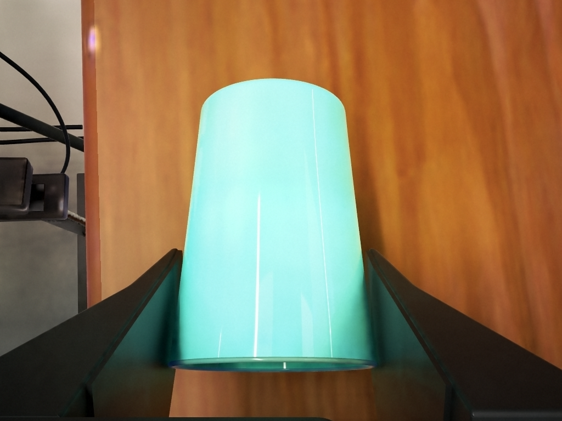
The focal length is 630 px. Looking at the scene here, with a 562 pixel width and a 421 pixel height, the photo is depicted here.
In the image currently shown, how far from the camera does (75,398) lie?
0.305 feet

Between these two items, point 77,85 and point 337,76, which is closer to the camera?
point 337,76

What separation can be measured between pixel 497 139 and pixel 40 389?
18.7 cm

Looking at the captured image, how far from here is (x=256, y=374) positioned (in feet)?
0.701

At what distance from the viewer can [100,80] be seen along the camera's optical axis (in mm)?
231

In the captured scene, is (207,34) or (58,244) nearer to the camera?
(207,34)

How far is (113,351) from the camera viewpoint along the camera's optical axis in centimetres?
10.7

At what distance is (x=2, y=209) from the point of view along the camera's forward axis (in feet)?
0.892

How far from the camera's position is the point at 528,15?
24.1 centimetres

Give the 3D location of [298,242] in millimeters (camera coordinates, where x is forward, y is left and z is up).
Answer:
(136, -4, -7)

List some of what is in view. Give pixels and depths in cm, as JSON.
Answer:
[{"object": "mint-green cup", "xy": [248, 200], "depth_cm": 14.0}]

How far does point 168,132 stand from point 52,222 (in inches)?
6.60

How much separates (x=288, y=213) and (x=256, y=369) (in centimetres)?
5.5

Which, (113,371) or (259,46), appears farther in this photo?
(259,46)

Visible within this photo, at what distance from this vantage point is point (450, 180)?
0.749ft

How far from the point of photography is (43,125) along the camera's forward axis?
0.787 m

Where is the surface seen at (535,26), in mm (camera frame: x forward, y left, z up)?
(241, -97, 70)

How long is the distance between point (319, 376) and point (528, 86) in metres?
0.132
